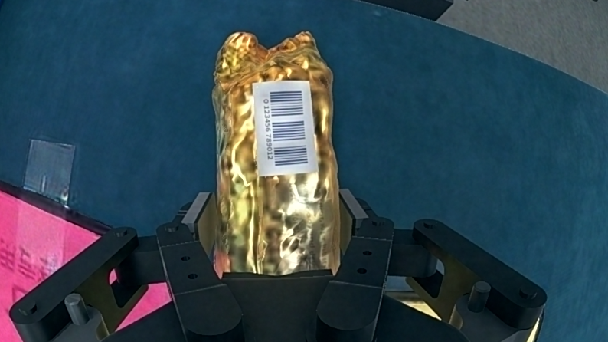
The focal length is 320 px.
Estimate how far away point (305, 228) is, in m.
0.12
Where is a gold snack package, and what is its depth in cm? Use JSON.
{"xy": [274, 149], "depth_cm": 13.3}
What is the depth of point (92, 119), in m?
0.21
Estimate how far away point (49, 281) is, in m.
0.06
